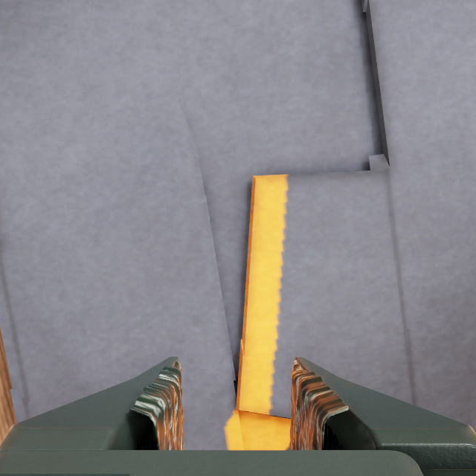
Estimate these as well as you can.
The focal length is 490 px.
How far away from the fingertips is the spot at pixel (416, 175)? [m] approx. 0.112 m
Is the spot at pixel (164, 107) leftward or rightward of the gripper? left
Which way, up or down in its own camera frame, should the end effector shift to point directly at the spot at pixel (164, 107)? up
